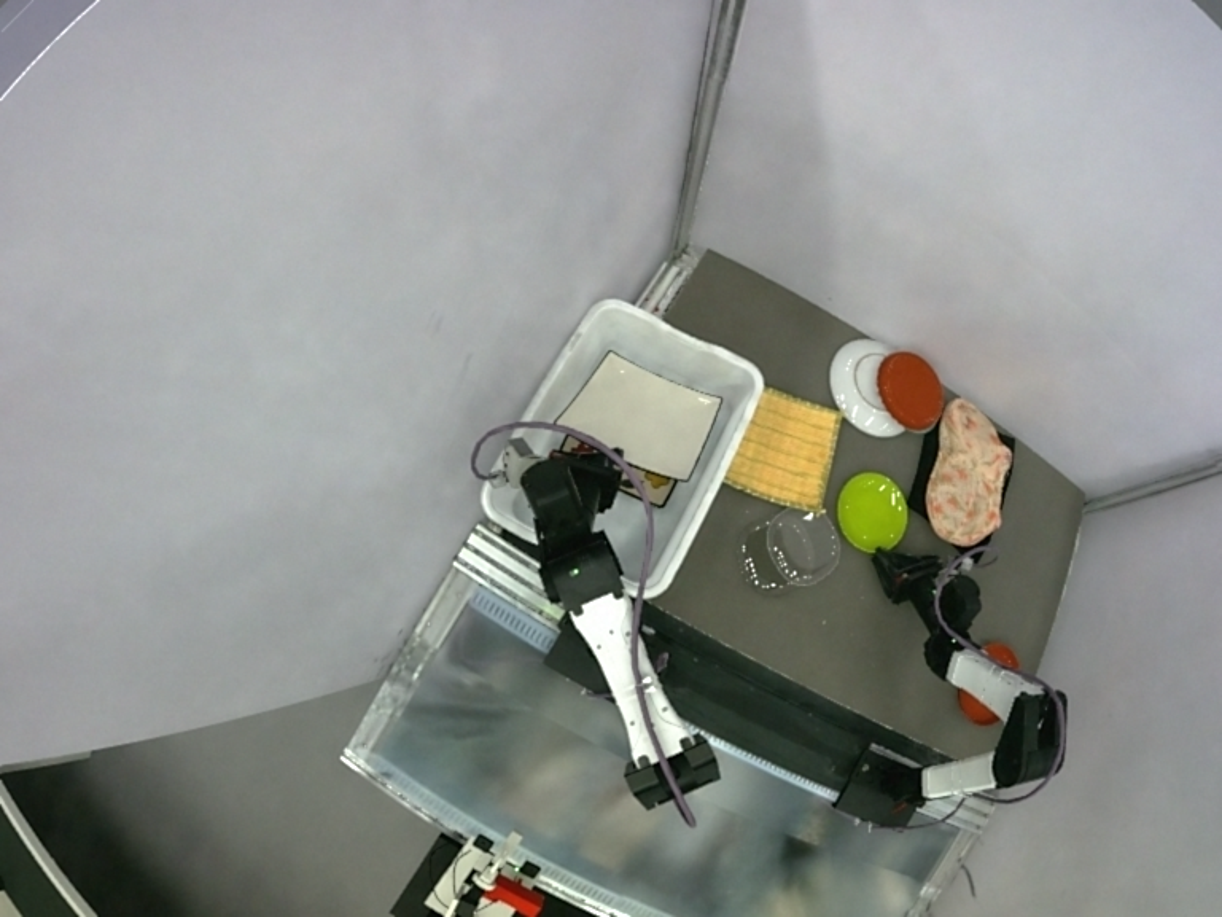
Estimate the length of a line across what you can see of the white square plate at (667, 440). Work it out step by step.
True size ≈ 21.7 cm
Opposite edges: (579, 390), (706, 444)
Size in the image = sqrt((706 - 579)^2 + (444 - 390)^2) = 138 px
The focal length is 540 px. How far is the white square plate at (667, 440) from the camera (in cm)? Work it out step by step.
Depth = focal length * true size / size in the image = 540 * 21.7 / 138 = 84.9 cm
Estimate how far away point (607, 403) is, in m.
0.86
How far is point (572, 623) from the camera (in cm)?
87.8
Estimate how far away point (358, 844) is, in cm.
140.5
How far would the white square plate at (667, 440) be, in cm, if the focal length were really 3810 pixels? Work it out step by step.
Depth = focal length * true size / size in the image = 3810 * 21.7 / 138 = 599.1 cm
